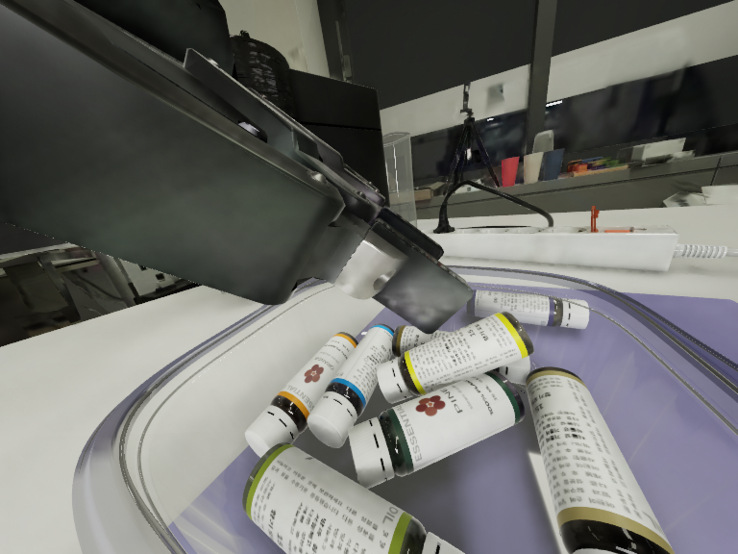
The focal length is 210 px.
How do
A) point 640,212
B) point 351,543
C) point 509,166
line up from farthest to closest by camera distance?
point 509,166 > point 640,212 > point 351,543

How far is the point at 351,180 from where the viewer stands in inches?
3.78

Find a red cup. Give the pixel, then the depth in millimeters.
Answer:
(510,164), 1173 millimeters

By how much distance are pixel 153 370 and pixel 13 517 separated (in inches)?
4.01

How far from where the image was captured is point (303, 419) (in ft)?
0.354

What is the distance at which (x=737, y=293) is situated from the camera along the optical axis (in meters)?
0.174

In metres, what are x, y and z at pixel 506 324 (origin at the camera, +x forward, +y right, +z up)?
(0.103, 0.067, -0.023)

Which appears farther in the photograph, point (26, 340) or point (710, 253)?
point (26, 340)

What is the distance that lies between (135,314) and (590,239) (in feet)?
2.131

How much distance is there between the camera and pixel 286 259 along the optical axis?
4.0 cm

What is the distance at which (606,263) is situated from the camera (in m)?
0.247

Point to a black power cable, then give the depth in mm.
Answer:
[545, 214], 289 mm

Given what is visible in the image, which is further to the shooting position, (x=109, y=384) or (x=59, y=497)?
(x=109, y=384)

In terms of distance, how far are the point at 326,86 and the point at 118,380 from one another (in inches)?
16.95

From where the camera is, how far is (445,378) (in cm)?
10.7

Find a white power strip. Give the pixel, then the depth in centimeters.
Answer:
(604, 246), 24.3 centimeters

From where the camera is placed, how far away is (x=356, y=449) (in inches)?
3.30

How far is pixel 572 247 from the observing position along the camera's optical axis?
0.862 feet

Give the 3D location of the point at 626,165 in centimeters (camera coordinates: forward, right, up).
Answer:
(104.0, 125.2, 54.0)

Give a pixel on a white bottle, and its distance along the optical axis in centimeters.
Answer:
[423,378], 10.9 centimeters

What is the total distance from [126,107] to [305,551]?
108 millimetres
